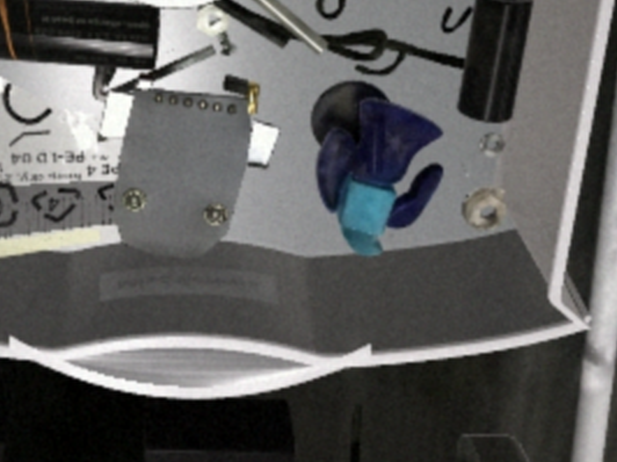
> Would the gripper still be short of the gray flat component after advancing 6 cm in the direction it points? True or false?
True
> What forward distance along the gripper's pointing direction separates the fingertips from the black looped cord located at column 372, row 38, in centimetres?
12.4 cm
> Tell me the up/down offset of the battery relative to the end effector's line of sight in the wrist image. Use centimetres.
Up: 1.9 cm
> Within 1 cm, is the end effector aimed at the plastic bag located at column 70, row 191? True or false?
False
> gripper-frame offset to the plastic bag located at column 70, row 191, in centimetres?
Left: 1.2 cm, down: 1.9 cm, forward: 11.9 cm
